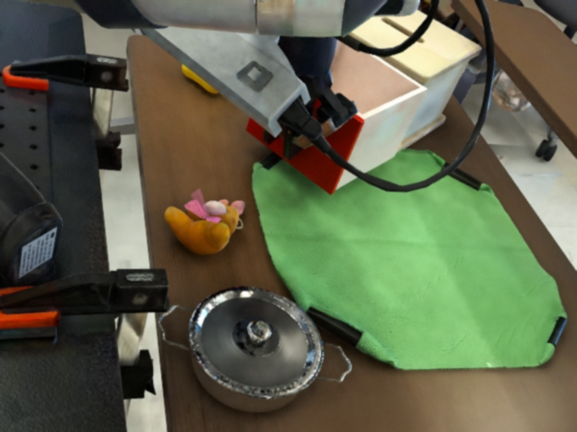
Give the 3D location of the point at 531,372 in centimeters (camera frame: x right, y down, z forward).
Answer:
(21.2, 13.7, 58.7)

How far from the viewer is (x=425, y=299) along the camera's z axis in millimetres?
612

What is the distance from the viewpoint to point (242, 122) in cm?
74.6

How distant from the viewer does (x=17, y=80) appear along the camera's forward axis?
0.591 meters

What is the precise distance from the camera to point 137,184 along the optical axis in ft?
5.575

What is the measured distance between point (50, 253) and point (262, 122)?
0.535ft

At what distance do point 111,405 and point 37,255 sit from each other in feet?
0.349

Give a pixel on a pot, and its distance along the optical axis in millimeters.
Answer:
(259, 406), 468 millimeters

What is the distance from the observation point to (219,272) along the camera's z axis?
0.568 metres

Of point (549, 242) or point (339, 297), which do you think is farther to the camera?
point (549, 242)

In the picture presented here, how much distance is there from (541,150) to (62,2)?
1.719m

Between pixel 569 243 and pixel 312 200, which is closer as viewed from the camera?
pixel 312 200

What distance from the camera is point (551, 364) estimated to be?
0.601 meters

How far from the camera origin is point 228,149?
701mm

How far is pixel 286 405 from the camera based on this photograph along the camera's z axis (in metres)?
0.489

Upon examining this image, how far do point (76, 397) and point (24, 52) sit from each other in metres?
0.393

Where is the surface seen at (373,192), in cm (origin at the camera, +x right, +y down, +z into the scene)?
(9.0, -2.5, 71.3)

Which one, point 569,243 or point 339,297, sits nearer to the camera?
point 339,297

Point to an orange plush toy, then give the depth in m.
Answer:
[207, 219], 0.571 m
